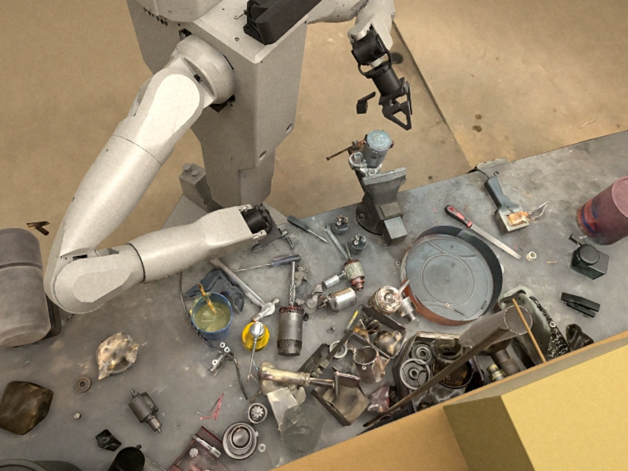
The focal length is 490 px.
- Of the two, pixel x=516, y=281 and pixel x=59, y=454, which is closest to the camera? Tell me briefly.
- Closer: pixel x=59, y=454
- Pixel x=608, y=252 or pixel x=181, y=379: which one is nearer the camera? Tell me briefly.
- The closer one is pixel x=181, y=379.
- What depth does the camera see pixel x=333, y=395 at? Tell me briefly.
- It's roughly 132 centimeters from the lens.
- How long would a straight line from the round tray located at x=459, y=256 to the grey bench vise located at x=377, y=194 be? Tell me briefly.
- I get 36 centimeters.
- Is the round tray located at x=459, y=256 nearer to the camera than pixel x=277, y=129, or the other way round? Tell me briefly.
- Pixel x=277, y=129 sits closer.
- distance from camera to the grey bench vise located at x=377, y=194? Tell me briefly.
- 153 centimeters.
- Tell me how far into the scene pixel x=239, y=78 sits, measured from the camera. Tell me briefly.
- It's 105 centimeters away.
